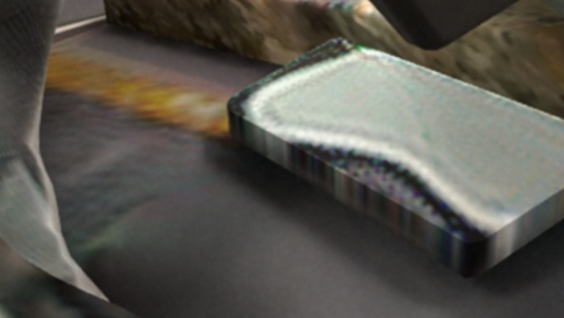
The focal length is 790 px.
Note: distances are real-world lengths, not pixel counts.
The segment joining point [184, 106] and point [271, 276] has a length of 2.5 inches.
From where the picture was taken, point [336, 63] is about 5.9 inches away.
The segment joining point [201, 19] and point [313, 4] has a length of 1.4 inches.
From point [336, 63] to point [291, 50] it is 1.0 inches.
